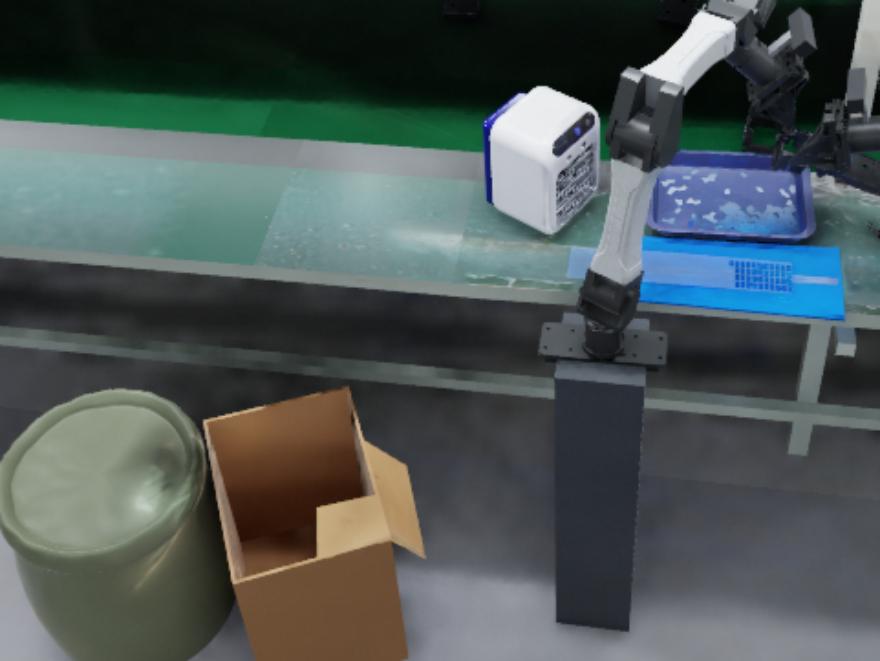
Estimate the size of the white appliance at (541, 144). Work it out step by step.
True size ≈ 25.1 cm
Opposite edges: (541, 86), (541, 232)
Apparent size = 232 - 86 = 146 px
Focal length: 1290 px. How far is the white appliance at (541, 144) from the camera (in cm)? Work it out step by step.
Distance from the camera = focal length * true size / apparent size = 1290 * 25.1 / 146 = 221.8 cm
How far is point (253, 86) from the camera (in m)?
2.667
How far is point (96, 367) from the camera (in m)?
3.051
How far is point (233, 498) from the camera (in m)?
2.546
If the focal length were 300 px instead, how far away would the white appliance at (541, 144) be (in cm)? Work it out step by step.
Distance from the camera = focal length * true size / apparent size = 300 * 25.1 / 146 = 51.6 cm
